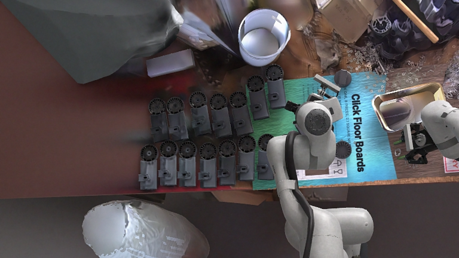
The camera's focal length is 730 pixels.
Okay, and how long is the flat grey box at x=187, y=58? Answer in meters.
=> 0.18
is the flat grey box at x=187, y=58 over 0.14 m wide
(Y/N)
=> N
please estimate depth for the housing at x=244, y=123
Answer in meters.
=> 2.57
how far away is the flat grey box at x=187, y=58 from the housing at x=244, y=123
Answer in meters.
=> 0.33
